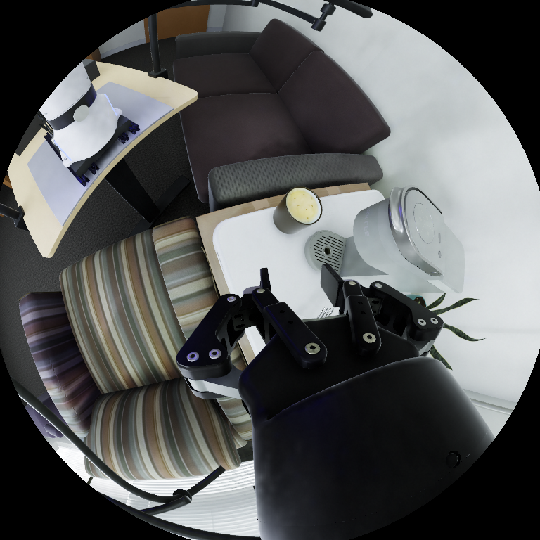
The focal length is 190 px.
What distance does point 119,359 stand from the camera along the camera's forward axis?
1.744ft

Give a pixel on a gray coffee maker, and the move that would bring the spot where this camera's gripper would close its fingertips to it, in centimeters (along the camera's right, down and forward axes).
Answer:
(377,246), offset (13.5, -3.9, 8.1)

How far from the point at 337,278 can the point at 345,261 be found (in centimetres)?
36.7

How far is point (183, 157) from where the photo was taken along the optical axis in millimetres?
1039

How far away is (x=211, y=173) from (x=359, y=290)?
1.797ft

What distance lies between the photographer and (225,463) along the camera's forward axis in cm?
31.9

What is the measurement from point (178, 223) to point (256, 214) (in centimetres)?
21.2

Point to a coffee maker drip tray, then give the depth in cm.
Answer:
[315,268], 46.7 cm

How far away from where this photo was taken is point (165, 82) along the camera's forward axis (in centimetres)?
32.8

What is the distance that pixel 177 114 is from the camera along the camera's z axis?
1.031 meters

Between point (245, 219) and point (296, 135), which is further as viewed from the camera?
point (296, 135)

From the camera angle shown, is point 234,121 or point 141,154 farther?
point 141,154

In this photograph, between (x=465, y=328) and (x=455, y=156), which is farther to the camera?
(x=465, y=328)

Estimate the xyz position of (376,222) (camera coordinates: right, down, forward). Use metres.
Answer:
(0.151, -0.067, 0.241)

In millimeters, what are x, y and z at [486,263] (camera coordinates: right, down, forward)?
(790, -24, 383)

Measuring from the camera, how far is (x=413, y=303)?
0.309 ft

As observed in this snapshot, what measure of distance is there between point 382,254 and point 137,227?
1109 millimetres

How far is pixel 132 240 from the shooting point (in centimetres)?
60.6

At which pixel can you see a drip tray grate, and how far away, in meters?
(327,252), 0.482 meters

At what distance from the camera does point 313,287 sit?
0.484 m
